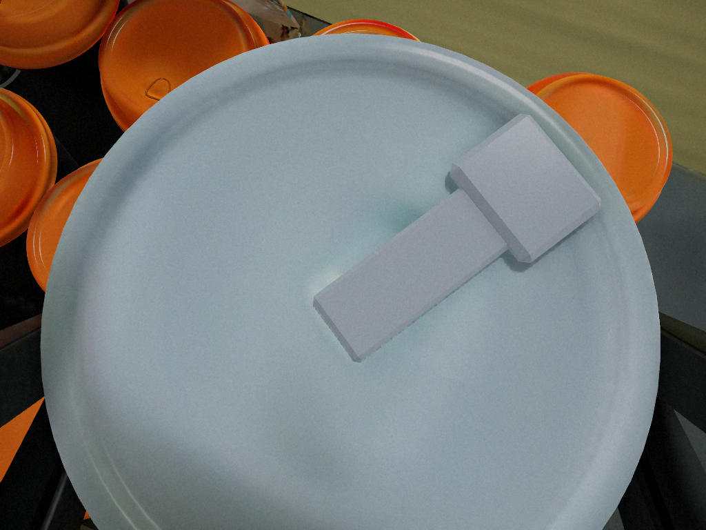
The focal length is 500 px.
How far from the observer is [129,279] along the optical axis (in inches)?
2.57

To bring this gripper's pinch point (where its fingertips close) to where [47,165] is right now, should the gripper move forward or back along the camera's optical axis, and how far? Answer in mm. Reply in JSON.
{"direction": "forward", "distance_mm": 161}

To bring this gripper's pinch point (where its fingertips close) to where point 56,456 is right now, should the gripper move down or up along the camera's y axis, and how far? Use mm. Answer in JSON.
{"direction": "down", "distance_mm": 17}

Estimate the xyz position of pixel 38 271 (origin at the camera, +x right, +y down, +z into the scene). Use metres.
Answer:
(-0.141, 0.003, 0.222)

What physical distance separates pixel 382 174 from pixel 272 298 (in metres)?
0.022

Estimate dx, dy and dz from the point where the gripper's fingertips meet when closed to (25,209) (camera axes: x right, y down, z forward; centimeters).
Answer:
(-16.0, -3.8, 15.8)

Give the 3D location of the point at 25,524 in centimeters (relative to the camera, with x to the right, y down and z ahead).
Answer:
(-4.5, 3.5, 6.8)

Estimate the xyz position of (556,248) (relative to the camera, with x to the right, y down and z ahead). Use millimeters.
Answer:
(26, -2, 65)

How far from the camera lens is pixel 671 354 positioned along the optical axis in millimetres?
65

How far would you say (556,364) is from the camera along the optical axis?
2.46 inches

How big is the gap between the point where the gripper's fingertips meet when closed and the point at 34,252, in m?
0.199

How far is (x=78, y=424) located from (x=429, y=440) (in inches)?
1.71

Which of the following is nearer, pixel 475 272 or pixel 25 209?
pixel 475 272

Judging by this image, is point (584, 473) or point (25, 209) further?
point (25, 209)

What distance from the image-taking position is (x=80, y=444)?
0.200ft

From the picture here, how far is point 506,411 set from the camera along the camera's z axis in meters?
0.062

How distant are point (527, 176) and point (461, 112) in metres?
0.013

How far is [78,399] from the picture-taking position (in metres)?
0.062

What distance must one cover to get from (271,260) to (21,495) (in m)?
0.050

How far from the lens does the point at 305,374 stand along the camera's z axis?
6.3 cm

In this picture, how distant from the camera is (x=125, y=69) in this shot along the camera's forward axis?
238 millimetres

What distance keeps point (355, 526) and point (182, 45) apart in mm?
242

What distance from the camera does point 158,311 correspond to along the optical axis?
6.4cm

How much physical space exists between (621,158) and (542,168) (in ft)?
0.674
